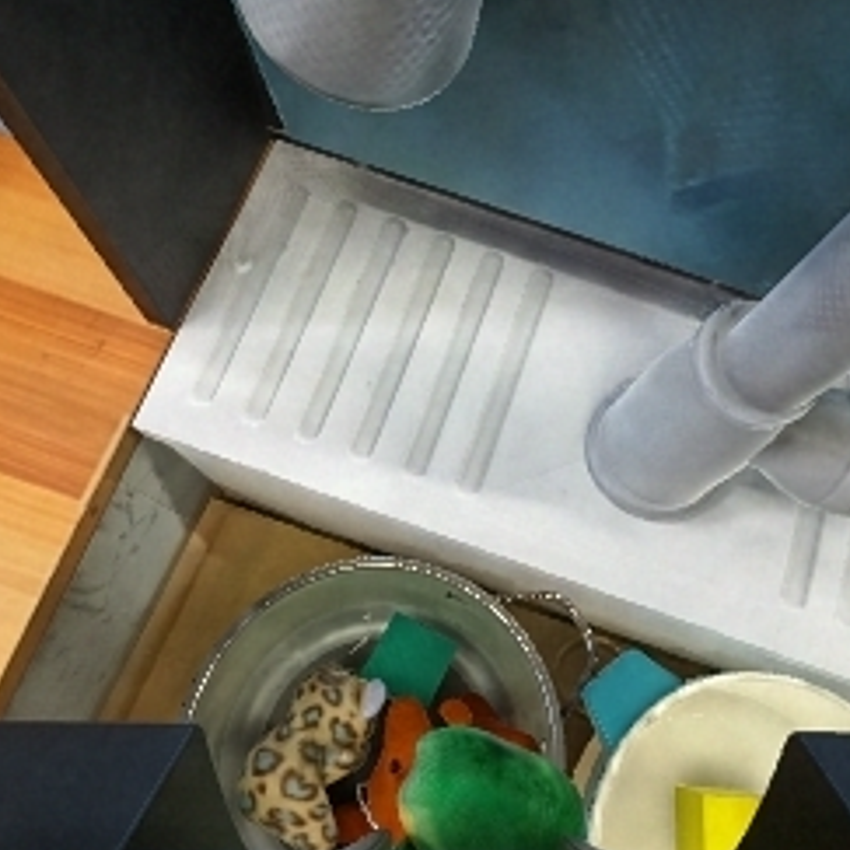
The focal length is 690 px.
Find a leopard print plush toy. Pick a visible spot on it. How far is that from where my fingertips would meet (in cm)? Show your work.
Where the fingertips would meet: pixel (467, 848), depth ~ 14.6 cm
Leopard print plush toy: pixel (341, 732), depth ~ 25.5 cm
Forward = object depth - fingertip depth = 25.5 - 14.6 = 10.9 cm
Right of the fingertips ~ -4.6 cm
Down from the fingertips ~ 1.7 cm
Distance = sqrt(forward**2 + right**2 + down**2) = sqrt(10.9**2 + (-4.6)**2 + 1.7**2) = 12.0 cm
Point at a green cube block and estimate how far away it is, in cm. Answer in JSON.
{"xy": [414, 673], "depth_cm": 27.2}
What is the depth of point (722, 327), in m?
0.160
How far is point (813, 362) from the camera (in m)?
0.132
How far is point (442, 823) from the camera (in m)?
0.128
